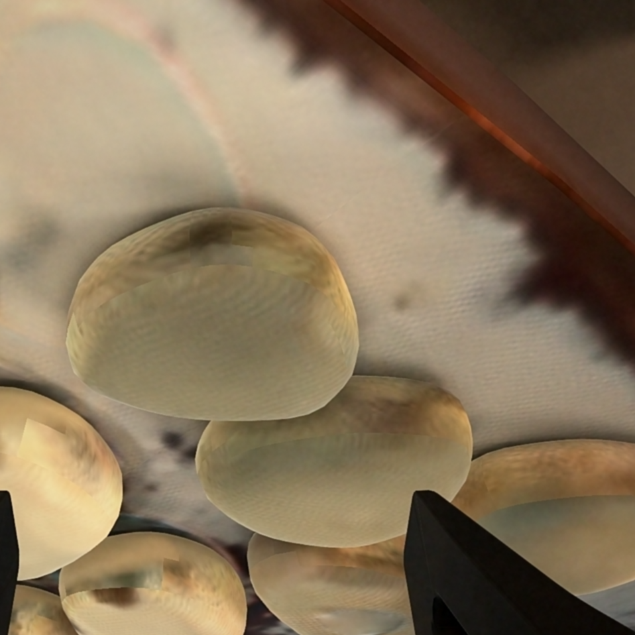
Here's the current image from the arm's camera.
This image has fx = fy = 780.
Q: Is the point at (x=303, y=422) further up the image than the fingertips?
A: Yep
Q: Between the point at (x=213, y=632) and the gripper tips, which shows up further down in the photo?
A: The point at (x=213, y=632)
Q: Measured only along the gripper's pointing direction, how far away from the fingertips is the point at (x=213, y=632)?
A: 5.4 centimetres
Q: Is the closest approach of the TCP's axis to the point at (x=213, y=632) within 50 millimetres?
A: Nope
